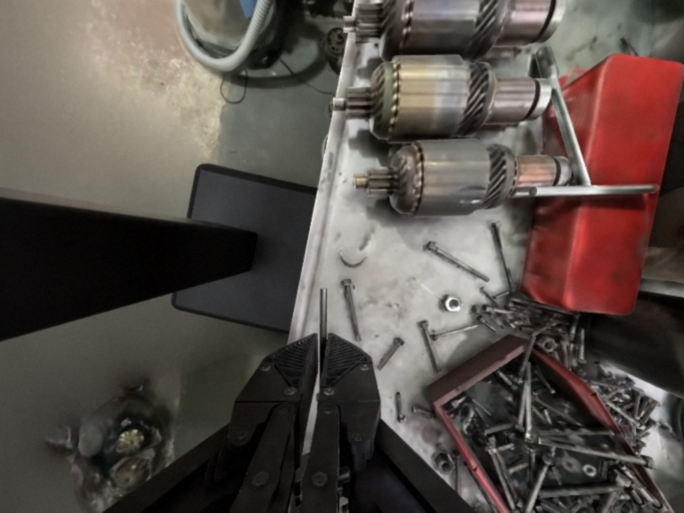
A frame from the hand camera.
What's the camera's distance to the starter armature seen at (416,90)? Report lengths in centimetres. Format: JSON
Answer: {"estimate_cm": 15.9}
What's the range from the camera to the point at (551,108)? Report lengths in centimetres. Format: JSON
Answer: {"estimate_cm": 21.2}
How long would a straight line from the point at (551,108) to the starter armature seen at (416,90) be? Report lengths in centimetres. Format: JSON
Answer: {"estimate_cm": 15.1}
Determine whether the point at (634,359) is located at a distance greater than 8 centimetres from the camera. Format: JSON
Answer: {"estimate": true}
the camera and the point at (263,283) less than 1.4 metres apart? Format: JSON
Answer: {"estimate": true}
